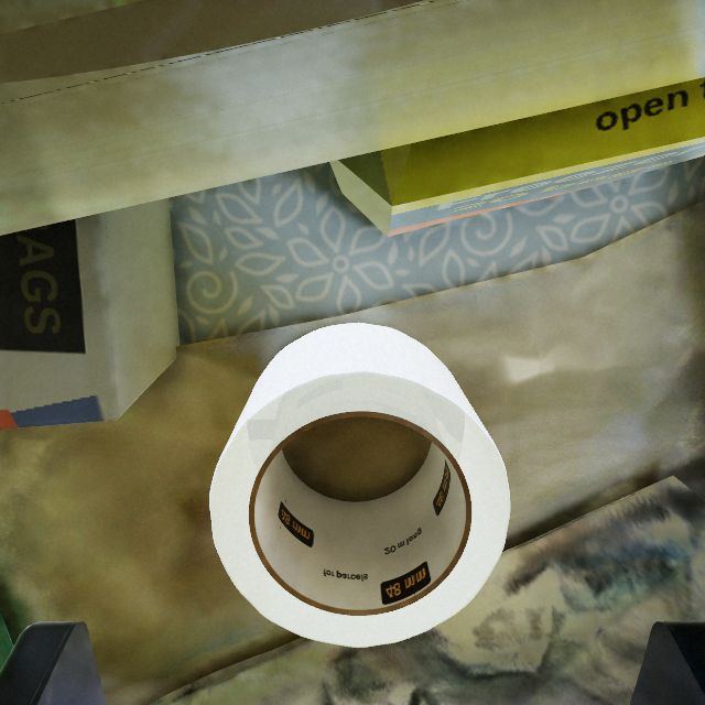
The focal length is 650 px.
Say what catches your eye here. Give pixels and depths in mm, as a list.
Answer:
- tape roll [273,549]: 133 mm

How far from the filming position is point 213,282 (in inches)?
6.61

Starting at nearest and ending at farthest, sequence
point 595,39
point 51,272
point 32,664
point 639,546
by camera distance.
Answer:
point 595,39
point 32,664
point 51,272
point 639,546

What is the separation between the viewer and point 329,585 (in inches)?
5.37

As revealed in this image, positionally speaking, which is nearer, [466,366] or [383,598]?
[383,598]

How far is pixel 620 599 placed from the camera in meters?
0.155

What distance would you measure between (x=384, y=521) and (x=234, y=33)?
12.4 centimetres

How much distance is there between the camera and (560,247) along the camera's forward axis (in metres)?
0.167

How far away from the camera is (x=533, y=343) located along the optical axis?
0.548 feet

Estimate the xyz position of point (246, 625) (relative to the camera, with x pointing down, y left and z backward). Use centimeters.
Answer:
(7.8, 3.0, -18.6)

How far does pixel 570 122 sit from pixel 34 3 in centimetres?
6.4

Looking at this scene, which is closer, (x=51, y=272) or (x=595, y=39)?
(x=595, y=39)

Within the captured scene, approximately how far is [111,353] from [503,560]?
0.369 ft

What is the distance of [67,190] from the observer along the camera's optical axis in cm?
4.0

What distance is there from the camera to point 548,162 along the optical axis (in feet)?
0.285

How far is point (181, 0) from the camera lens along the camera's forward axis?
0.065 metres

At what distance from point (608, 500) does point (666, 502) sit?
0.054ft

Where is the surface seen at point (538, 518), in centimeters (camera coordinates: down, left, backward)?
(4.5, -5.1, -17.8)
